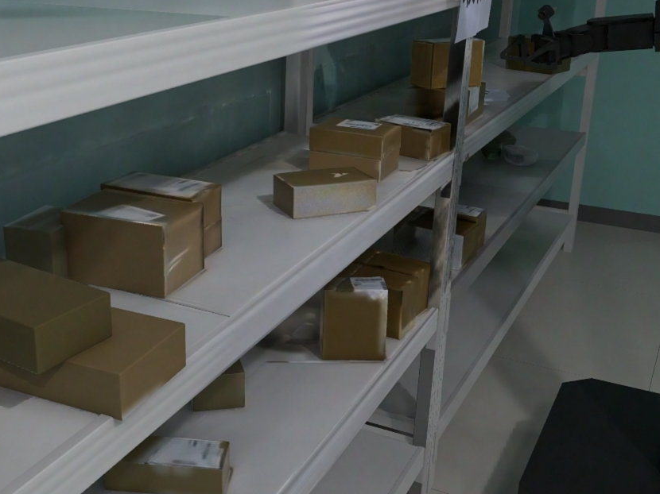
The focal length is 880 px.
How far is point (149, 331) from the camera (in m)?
0.93
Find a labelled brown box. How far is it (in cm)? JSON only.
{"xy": [363, 330], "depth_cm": 172.3}
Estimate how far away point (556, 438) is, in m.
2.01
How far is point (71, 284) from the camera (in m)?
0.91
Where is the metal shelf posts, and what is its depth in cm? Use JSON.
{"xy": [448, 213], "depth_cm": 189.6}
